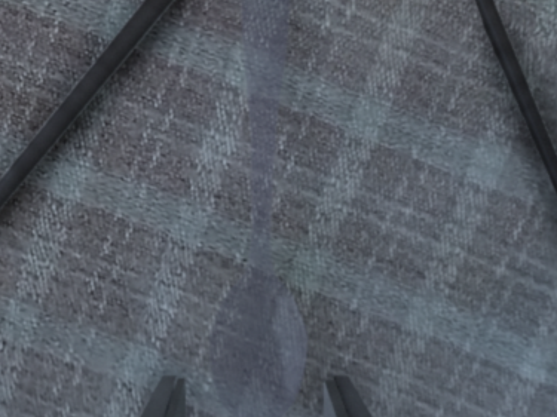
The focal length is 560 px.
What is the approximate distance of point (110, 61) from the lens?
16.0 cm

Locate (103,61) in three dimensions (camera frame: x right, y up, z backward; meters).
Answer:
(-0.050, 0.042, -0.159)

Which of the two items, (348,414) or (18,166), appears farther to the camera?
(18,166)

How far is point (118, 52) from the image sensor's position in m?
0.16

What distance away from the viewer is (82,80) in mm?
160

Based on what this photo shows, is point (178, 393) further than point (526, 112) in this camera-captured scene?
No

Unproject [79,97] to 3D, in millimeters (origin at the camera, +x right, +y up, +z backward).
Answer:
(-58, 32, -160)

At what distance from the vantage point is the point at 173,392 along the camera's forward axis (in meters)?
0.15

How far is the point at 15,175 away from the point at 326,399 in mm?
111

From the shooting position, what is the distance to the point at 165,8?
161 millimetres

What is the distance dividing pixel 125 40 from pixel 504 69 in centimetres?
11.0

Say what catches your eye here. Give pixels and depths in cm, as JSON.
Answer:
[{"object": "black chopstick", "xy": [493, 21], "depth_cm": 16.5}]

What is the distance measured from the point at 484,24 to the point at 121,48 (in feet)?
0.34

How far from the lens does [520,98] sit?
169 mm

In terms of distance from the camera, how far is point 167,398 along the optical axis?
0.15 m

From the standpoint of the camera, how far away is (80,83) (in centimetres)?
16.0
